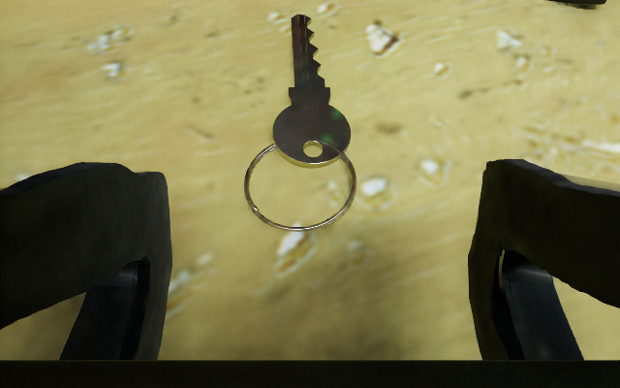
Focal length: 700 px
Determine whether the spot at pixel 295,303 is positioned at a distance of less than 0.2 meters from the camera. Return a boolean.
True
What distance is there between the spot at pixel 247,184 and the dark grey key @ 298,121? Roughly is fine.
Around 0.02 meters, point to point.
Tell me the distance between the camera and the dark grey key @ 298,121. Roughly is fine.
Roughly 0.14 meters from the viewpoint.
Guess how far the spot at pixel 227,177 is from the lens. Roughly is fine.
0.14 meters or so.
